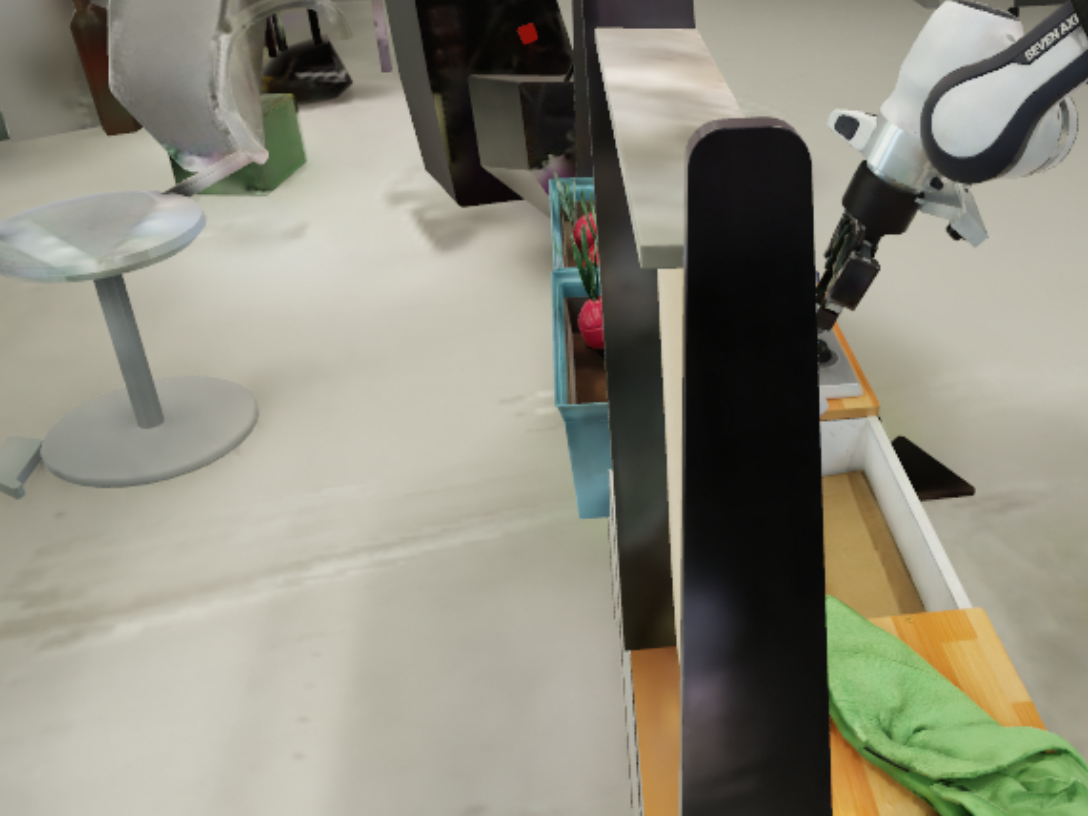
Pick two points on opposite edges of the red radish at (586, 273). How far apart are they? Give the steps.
Physical size: about 11.2 cm
Endpoints: (582, 225), (593, 348)
Size in the image = sqrt((593 - 582)^2 + (348 - 225)^2) = 123 px
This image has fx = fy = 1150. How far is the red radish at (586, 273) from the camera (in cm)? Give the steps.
Depth = focal length * physical size / size in the image = 1150 * 11.2 / 123 = 104.7 cm
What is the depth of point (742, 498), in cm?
41.7
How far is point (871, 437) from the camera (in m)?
1.199
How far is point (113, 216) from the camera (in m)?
2.093
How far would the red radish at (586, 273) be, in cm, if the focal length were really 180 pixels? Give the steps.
Depth = focal length * physical size / size in the image = 180 * 11.2 / 123 = 16.4 cm
